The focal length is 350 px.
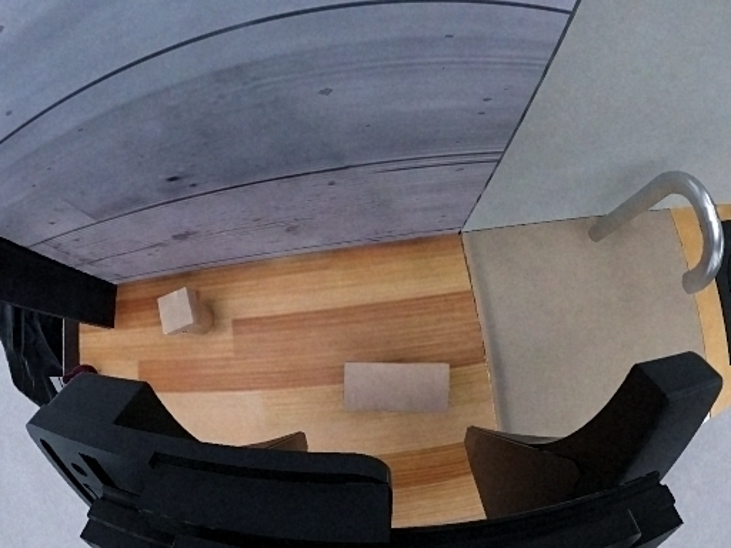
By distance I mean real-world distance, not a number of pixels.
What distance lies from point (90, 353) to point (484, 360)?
1.207ft

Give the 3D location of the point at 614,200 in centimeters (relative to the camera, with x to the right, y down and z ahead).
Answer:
(21.7, -6.4, 24.2)

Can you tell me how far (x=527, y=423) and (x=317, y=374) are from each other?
17.1 cm

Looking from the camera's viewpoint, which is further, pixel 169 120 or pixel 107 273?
pixel 107 273

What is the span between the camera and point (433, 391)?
0.182m

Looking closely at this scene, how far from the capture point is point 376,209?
0.214 meters

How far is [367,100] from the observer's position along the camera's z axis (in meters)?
0.119

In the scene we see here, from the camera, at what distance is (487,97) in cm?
12.1

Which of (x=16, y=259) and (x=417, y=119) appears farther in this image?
(x=16, y=259)

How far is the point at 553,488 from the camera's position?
2.59 inches

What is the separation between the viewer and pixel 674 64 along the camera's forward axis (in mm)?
89

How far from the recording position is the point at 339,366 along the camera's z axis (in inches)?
10.01

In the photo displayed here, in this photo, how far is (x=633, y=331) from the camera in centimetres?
24.7

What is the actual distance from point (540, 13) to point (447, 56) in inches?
1.42

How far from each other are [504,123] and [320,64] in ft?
0.288

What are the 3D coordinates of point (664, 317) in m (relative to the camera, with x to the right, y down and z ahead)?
(0.293, 0.043, 0.248)

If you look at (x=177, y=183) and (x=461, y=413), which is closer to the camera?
(x=177, y=183)

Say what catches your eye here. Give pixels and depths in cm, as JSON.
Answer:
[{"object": "plain wooden flat block", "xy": [400, 388], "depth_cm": 18.3}, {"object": "plain wooden cube", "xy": [182, 313], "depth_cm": 22.5}]
